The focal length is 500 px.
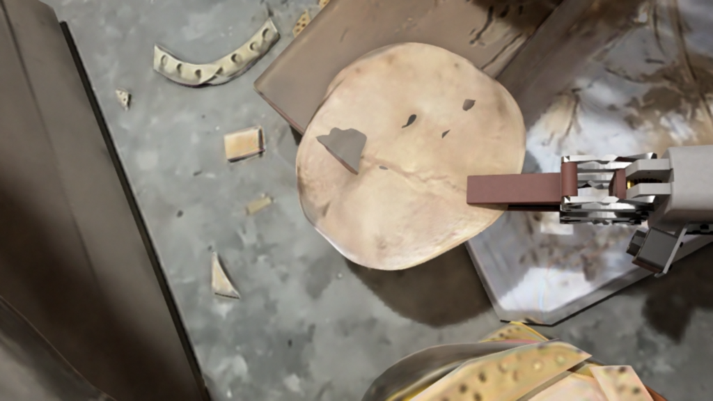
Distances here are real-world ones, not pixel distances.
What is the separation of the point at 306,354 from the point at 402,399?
248 mm

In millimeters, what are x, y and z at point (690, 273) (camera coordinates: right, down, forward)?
(276, 61, 417)

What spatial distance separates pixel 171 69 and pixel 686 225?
50.9 centimetres

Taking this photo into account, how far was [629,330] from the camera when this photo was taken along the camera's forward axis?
1.367 feet

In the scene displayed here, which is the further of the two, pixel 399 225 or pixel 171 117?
pixel 171 117

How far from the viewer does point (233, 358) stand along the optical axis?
481 millimetres

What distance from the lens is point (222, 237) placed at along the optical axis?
51.2 cm

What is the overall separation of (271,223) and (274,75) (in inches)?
5.81

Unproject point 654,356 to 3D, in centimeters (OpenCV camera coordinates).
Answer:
(24.1, 12.6, 40.9)

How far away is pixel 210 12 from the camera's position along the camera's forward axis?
1.896 feet

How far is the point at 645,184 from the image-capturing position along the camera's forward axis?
30.4cm

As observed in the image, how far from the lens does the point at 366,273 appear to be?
0.47m

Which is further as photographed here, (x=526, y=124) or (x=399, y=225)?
(x=526, y=124)

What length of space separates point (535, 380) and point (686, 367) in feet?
0.88

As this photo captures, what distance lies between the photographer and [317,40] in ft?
1.44

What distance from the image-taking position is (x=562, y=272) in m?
0.43

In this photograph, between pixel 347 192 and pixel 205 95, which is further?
pixel 205 95
